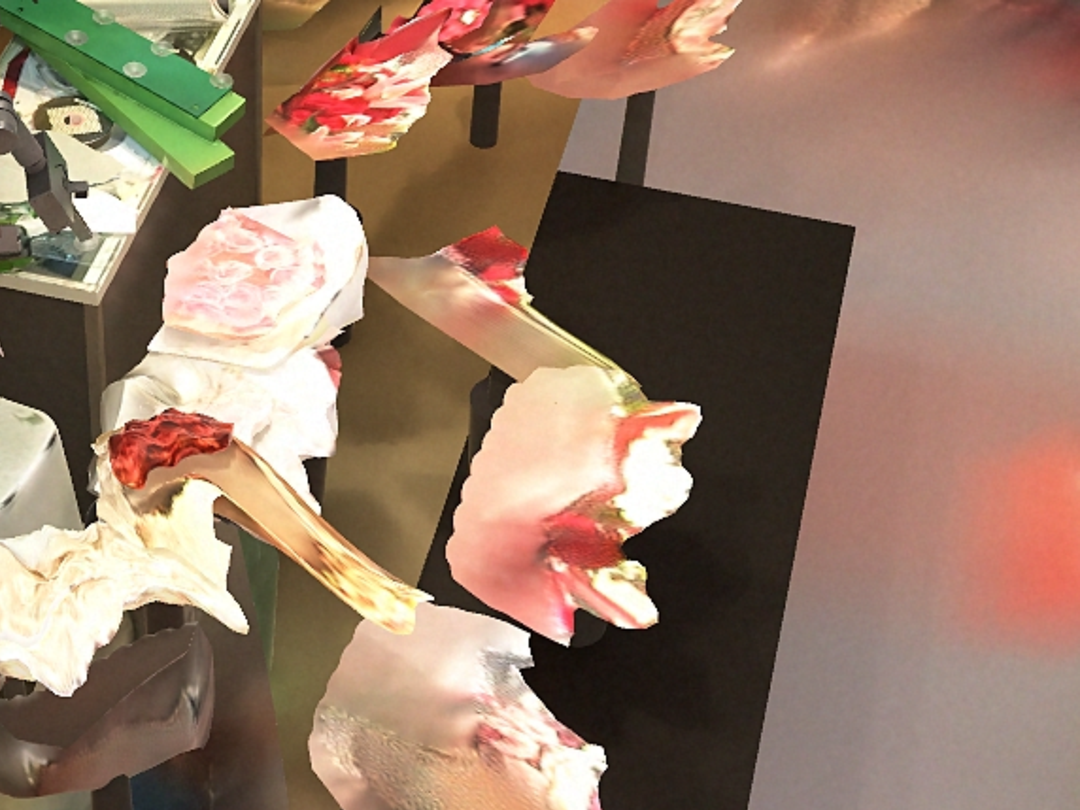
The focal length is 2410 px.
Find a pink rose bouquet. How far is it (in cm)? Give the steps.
Pixel: (301, 255)
Endpoints: (168, 261), (362, 293)
Span in pixels = sqrt((362 - 168)^2 + (293 - 261)^2) = 197 px
Physical span ≈ 36.0 cm
Distance from the camera = focal length * physical span / span in pixels = 2410 * 36.0 / 197 = 440.4 cm
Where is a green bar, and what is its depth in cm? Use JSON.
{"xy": [216, 123], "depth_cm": 434.6}
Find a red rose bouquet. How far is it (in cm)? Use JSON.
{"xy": [187, 457], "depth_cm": 376.8}
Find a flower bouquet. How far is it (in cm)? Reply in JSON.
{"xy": [354, 99], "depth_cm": 468.1}
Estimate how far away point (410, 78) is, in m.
4.730
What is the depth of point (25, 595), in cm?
355.5
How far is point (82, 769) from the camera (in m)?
3.692
